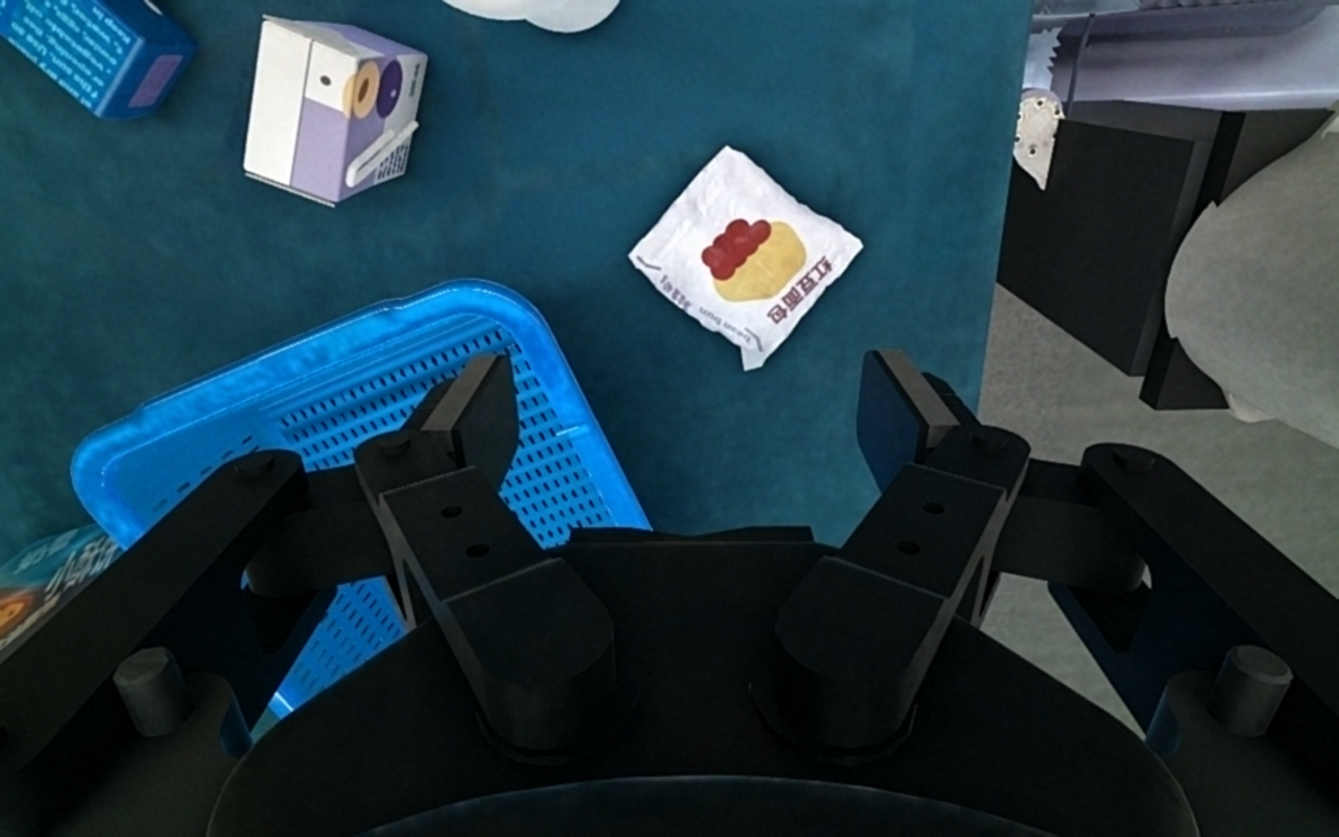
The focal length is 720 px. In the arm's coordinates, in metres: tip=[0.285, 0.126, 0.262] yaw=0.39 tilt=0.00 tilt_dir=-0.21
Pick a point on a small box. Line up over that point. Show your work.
Small box: at (334, 135)
Where the gripper would land: (680, 184)
Error right in the picture: about -0.151 m
Error up in the picture: about 0.036 m
Picture right, in the arm's axes = (cos(yaw), sin(yaw)) = (cos(0.39), sin(0.39)) = (0.925, 0.380)
Picture up, in the arm's axes = (-sin(yaw), cos(yaw)) = (-0.380, 0.925)
Move = error right * picture right + error up * picture up = -0.151 * (0.925, 0.380) + 0.036 * (-0.380, 0.925) = (-0.153, -0.024) m
Target = tip + move = (0.285, 0.126) + (-0.153, -0.024) = (0.132, 0.102) m
Length of the move = sqrt((-0.153)^2 + (-0.024)^2) = 0.155 m
Lined up to begin with (within 0.02 m)? 0.155 >= 0.02, so no
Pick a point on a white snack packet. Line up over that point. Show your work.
White snack packet: at (714, 251)
Where the gripper would land: (680, 184)
Error right in the picture: about 0.018 m
Error up in the picture: about -0.031 m
Picture right, in the arm's axes = (cos(yaw), sin(yaw)) = (cos(0.39), sin(0.39)) = (0.925, 0.380)
Picture up, in the arm's axes = (-sin(yaw), cos(yaw)) = (-0.380, 0.925)
Move = error right * picture right + error up * picture up = 0.018 * (0.925, 0.380) + (-0.031) * (-0.380, 0.925) = (0.028, -0.022) m
Target = tip + move = (0.285, 0.126) + (0.028, -0.022) = (0.313, 0.104) m
Length of the move = sqrt(0.028^2 + (-0.022)^2) = 0.036 m
Lined up to begin with (within 0.02 m)? 0.036 >= 0.02, so no
